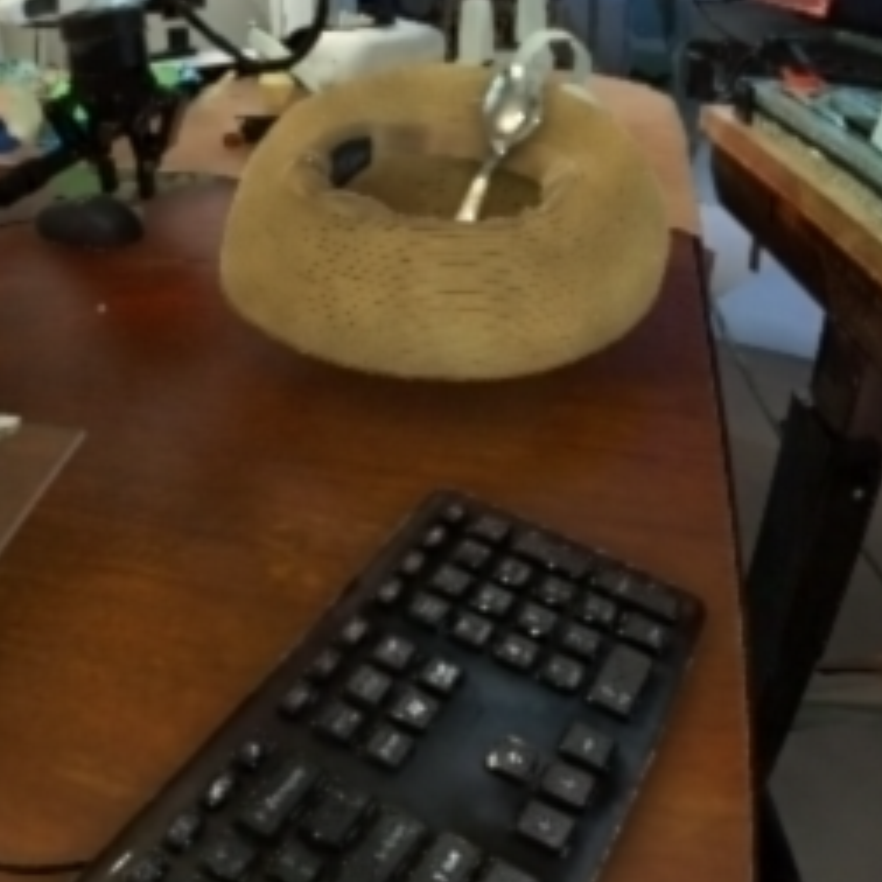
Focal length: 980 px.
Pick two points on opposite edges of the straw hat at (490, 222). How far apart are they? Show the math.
Real size ≈ 26.6 cm
Edges: (227, 222), (667, 222)
Size in the image = 667 - 227 = 440 px
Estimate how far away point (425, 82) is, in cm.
66.1
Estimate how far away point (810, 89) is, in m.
0.752
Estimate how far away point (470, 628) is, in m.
0.364
